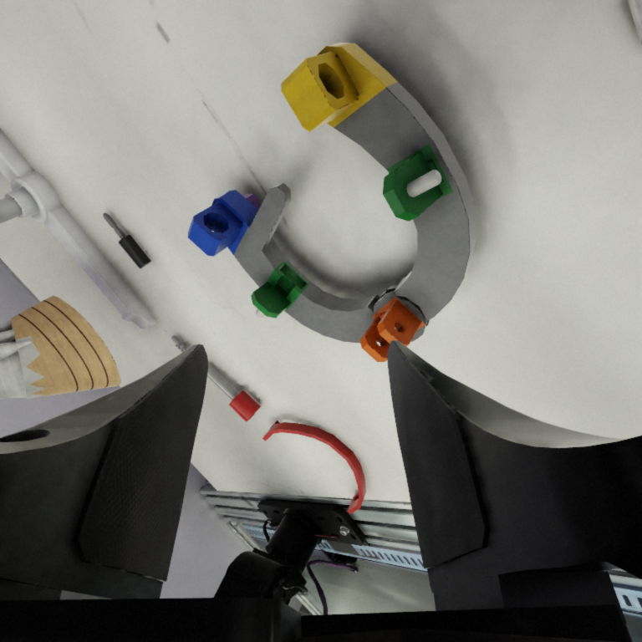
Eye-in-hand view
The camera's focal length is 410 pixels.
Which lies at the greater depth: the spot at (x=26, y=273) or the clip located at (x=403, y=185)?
spot at (x=26, y=273)
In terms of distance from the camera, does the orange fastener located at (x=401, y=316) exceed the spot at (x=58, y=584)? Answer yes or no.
Yes
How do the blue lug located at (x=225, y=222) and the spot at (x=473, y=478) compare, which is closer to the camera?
spot at (x=473, y=478)
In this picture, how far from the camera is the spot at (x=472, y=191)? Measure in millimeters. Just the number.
233
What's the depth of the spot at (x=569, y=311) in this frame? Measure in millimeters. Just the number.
245
